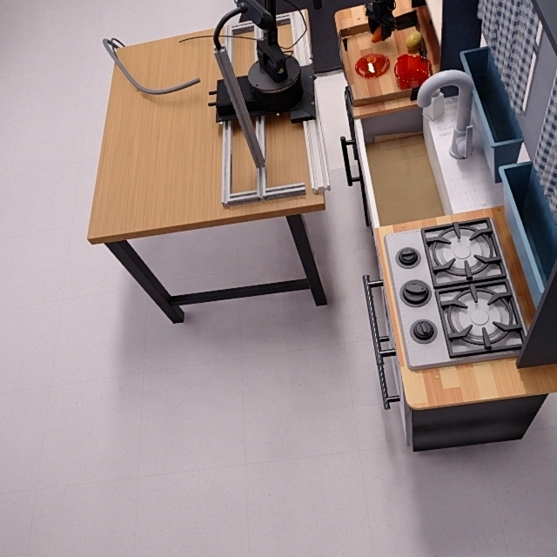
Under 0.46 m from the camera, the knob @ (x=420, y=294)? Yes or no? No
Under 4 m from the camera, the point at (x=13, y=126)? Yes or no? Yes
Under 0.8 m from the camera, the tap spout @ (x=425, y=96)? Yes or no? No
